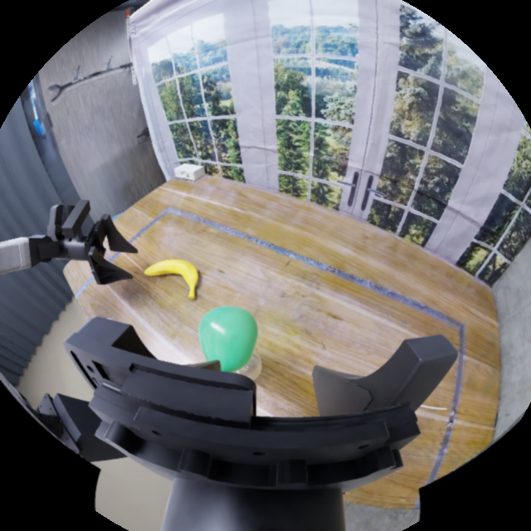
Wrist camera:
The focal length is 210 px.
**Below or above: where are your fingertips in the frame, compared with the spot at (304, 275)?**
Below

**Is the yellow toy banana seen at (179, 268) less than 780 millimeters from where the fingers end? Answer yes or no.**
Yes

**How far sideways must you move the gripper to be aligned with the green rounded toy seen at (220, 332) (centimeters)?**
left: 4.8

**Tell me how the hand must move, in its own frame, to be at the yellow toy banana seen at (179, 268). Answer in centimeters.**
left: 22.8 / down: 5.3 / forward: 31.8

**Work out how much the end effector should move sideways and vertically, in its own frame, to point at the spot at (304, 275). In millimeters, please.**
right: 77 / down: 77

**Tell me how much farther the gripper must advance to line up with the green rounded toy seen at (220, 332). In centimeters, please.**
4.4

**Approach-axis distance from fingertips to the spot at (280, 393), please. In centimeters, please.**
10.7

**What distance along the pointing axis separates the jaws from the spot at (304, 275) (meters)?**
0.344

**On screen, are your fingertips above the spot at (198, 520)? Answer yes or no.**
Yes

